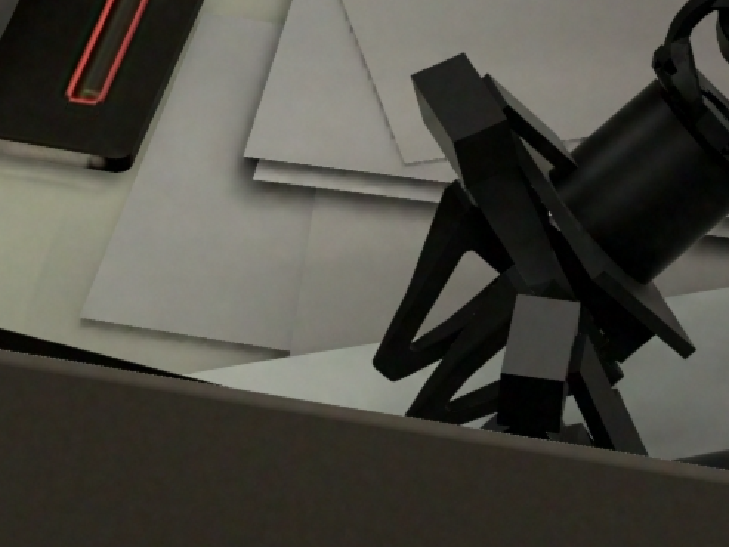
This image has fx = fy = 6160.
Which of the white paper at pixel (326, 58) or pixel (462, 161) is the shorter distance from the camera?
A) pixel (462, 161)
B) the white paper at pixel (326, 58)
A) pixel (462, 161)

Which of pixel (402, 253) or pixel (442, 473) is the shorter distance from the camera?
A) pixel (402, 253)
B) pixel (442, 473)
B) pixel (442, 473)

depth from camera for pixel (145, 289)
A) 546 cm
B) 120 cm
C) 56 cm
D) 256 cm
D) 256 cm

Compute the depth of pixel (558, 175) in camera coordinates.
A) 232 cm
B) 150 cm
A) 232 cm

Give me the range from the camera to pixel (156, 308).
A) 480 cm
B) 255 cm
B) 255 cm

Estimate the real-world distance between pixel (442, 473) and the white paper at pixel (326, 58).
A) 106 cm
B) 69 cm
A) 106 cm

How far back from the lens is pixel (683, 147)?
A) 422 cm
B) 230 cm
B) 230 cm

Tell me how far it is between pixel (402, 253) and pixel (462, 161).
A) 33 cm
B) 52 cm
A) 33 cm

